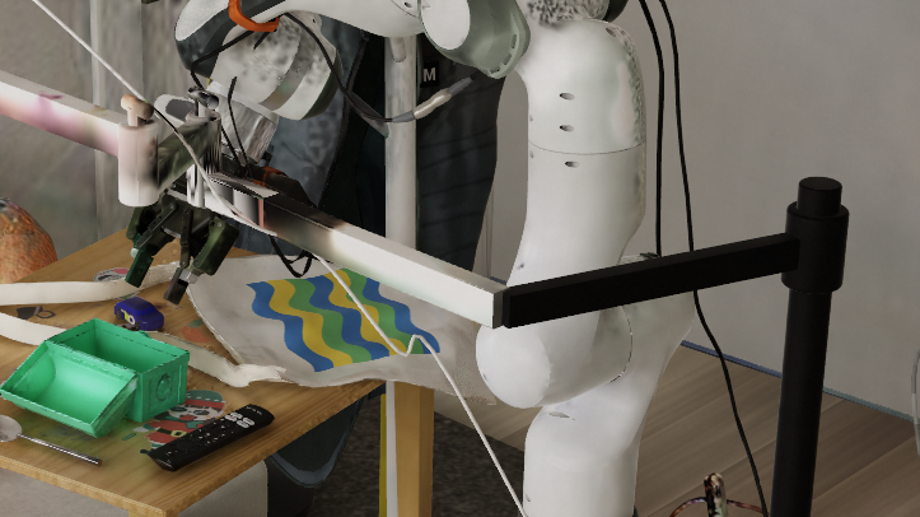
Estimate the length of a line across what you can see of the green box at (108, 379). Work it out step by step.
Real size ~ 16.1 cm
Edge pixels: (34, 350), (174, 406)
Size in the image = sqrt((174 - 34)**2 + (406 - 350)**2) = 151 px
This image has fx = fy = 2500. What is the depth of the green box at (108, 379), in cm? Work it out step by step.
Depth = focal length * real size / size in the image = 2500 * 16.1 / 151 = 266.6 cm
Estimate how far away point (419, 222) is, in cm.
319.3
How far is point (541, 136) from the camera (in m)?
2.30
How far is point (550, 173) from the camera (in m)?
2.31
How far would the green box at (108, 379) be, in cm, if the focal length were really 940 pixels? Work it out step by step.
Depth = focal length * real size / size in the image = 940 * 16.1 / 151 = 100.2 cm
